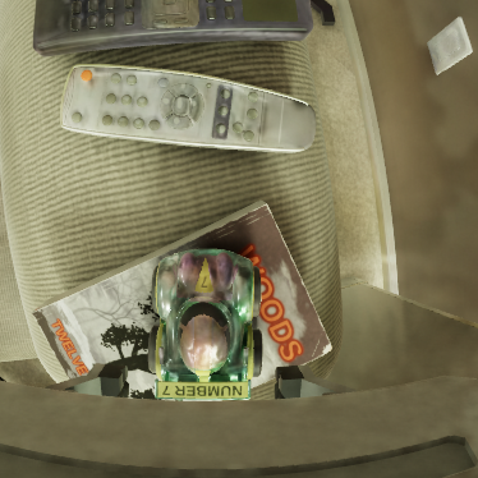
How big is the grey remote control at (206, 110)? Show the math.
Real span ≈ 16.7 cm
Edge pixels: (62, 95), (316, 122)
Span in pixels = sqrt((316 - 62)^2 + (122 - 95)^2) = 255 px
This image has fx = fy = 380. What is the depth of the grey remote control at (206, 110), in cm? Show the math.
Distance = focal length * real span / span in pixels = 380 * 16.7 / 255 = 24.9 cm
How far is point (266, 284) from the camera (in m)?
0.23
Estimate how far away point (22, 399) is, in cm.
9.9
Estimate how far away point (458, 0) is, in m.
0.52
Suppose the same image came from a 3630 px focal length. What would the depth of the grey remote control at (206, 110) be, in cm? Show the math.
Distance = focal length * real span / span in pixels = 3630 * 16.7 / 255 = 237.7 cm
